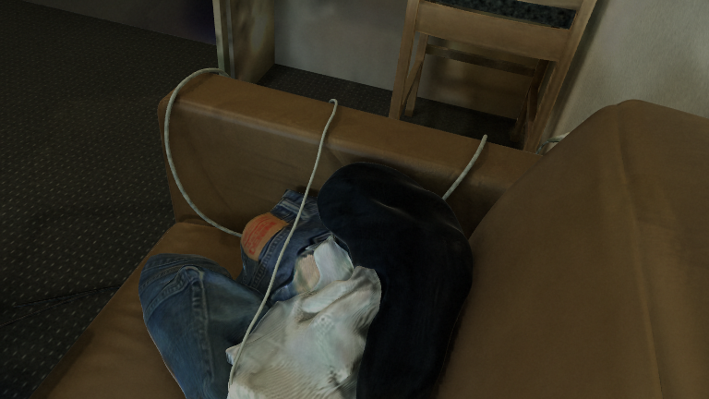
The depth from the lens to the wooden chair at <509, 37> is 1380 mm.
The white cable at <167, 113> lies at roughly 782 mm from the camera.
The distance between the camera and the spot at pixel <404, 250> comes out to 611 mm.
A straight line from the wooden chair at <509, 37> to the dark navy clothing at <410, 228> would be 953 mm long.
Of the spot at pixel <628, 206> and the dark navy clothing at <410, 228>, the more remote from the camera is the dark navy clothing at <410, 228>.
